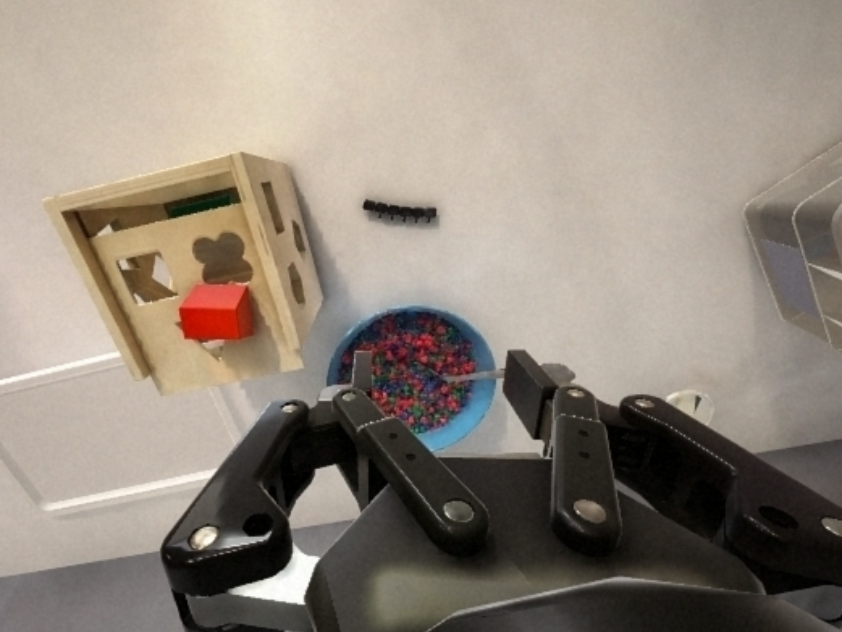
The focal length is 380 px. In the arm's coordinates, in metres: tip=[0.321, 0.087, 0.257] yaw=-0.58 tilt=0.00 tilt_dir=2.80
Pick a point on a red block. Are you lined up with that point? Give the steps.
Red block: at (210, 314)
Going straight down, the gripper lands at: (399, 262)
Offset right in the picture ≈ -0.140 m
Offset up in the picture ≈ -0.005 m
Picture right, in the arm's axes = (cos(yaw), sin(yaw)) = (cos(-0.58), sin(-0.58)) = (0.836, -0.548)
Picture up, in the arm's axes = (-sin(yaw), cos(yaw)) = (0.548, 0.836)
Move = offset right * picture right + offset up * picture up = -0.140 * (0.836, -0.548) + (-0.005) * (0.548, 0.836) = (-0.120, 0.073) m
Target = tip + move = (0.321, 0.087) + (-0.120, 0.073) = (0.201, 0.160) m
Distance to move = sqrt((-0.120)^2 + 0.073^2) = 0.140 m
Lined up (within 0.02 m)? 0.140 >= 0.02, so no
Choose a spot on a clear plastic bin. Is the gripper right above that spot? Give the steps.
Clear plastic bin: at (831, 303)
Going straight down, the gripper lands at: (399, 262)
Offset right in the picture ≈ 0.394 m
Offset up in the picture ≈ -0.027 m
Picture right, in the arm's axes = (cos(yaw), sin(yaw)) = (cos(-0.58), sin(-0.58)) = (0.836, -0.548)
Picture up, in the arm's axes = (-sin(yaw), cos(yaw)) = (0.548, 0.836)
Move = offset right * picture right + offset up * picture up = 0.394 * (0.836, -0.548) + (-0.027) * (0.548, 0.836) = (0.315, -0.238) m
Target = tip + move = (0.321, 0.087) + (0.315, -0.238) = (0.636, -0.151) m
Distance to move = sqrt(0.315^2 + (-0.238)^2) = 0.395 m
Lined up (within 0.02 m)? 0.395 >= 0.02, so no
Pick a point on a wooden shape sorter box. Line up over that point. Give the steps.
Wooden shape sorter box: at (264, 228)
Going straight down, the gripper lands at: (399, 262)
Offset right in the picture ≈ -0.102 m
Offset up in the picture ≈ 0.049 m
Picture right, in the arm's axes = (cos(yaw), sin(yaw)) = (cos(-0.58), sin(-0.58)) = (0.836, -0.548)
Picture up, in the arm's axes = (-sin(yaw), cos(yaw)) = (0.548, 0.836)
Move = offset right * picture right + offset up * picture up = -0.102 * (0.836, -0.548) + 0.049 * (0.548, 0.836) = (-0.058, 0.097) m
Target = tip + move = (0.321, 0.087) + (-0.058, 0.097) = (0.263, 0.184) m
Distance to move = sqrt((-0.058)^2 + 0.097^2) = 0.113 m
Lined up already (within 0.02 m)? 0.113 >= 0.02, so no
